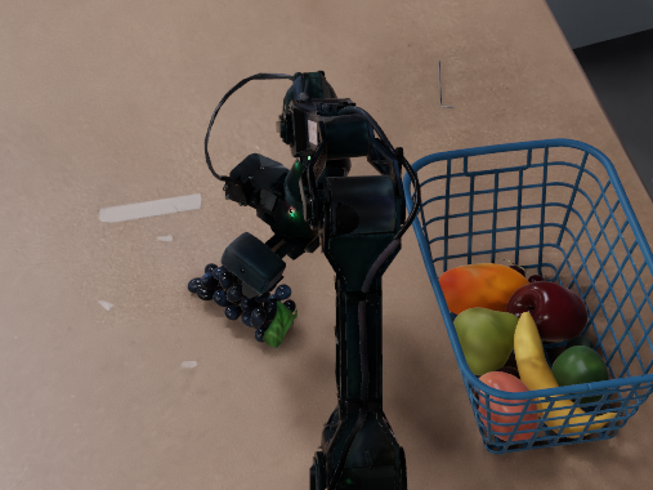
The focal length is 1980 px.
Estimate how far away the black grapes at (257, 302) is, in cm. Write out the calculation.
Physical size ≈ 12.3 cm
Endpoints: (207, 264), (290, 327)
Size in the image = √((290 − 207)² + (327 − 264)²) = 104 px
Depth = focal length × physical size ÷ size in the image = 1980 × 12.3 ÷ 104 = 234.2 cm
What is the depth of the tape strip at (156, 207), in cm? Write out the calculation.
Physical size ≈ 12.3 cm
Endpoints: (99, 216), (200, 201)
Size in the image = √((200 − 99)² + (216 − 201)²) = 102 px
Depth = focal length × physical size ÷ size in the image = 1980 × 12.3 ÷ 102 = 238.8 cm
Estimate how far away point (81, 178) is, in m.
2.395
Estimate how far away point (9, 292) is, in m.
2.266
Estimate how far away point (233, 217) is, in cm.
236.0
